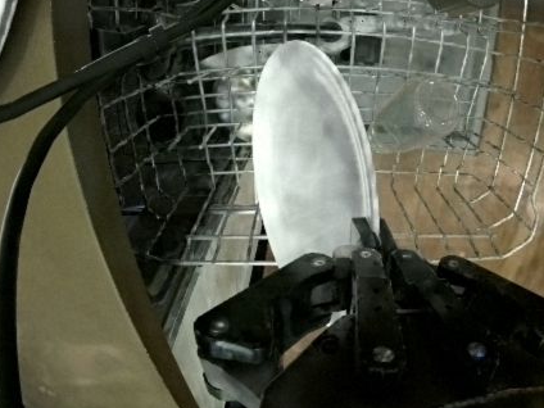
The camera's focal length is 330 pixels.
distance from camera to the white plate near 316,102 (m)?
about 0.203 metres

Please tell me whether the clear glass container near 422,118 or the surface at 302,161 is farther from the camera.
the clear glass container near 422,118

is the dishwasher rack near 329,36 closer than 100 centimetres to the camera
yes

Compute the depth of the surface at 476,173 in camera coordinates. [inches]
about 42.5 inches

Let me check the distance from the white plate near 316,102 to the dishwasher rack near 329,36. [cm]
about 27.4 centimetres

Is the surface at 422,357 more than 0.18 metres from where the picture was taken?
no

